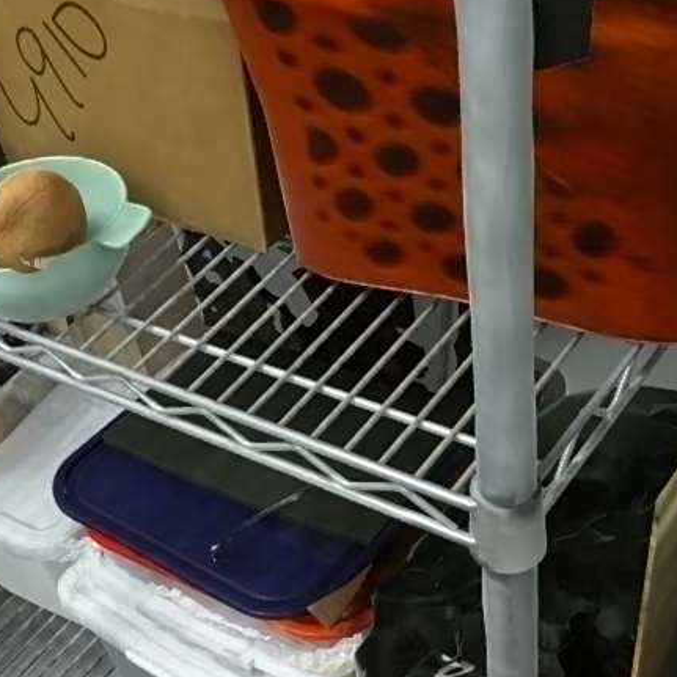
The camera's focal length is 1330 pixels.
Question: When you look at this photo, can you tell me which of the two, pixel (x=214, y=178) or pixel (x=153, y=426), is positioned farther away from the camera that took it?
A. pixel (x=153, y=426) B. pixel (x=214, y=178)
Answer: A

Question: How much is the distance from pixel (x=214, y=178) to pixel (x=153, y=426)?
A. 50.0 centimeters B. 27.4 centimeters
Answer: A

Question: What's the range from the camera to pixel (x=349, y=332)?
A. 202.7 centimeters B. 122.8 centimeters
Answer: B

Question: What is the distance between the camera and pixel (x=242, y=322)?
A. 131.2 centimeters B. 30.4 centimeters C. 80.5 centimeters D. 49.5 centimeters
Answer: A

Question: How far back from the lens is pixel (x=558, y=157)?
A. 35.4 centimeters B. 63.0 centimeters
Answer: B

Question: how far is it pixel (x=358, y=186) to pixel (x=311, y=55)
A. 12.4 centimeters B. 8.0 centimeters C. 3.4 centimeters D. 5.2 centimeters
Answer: B

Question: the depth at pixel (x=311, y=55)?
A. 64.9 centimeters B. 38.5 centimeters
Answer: A

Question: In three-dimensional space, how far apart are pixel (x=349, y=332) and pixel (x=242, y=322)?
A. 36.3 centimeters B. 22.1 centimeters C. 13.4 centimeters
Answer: C

